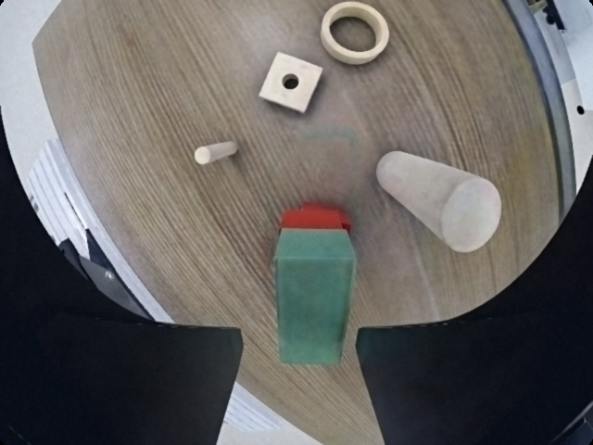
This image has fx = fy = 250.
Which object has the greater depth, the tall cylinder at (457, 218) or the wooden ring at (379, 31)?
The wooden ring, it's more distant.
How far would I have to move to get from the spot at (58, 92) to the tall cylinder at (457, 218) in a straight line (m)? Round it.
Just about 0.31 m.
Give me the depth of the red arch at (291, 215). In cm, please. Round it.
The depth is 13 cm.
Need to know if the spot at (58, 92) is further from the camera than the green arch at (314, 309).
yep
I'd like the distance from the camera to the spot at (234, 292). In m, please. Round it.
Looks like 0.20 m.
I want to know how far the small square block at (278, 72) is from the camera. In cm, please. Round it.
Close to 13 cm.
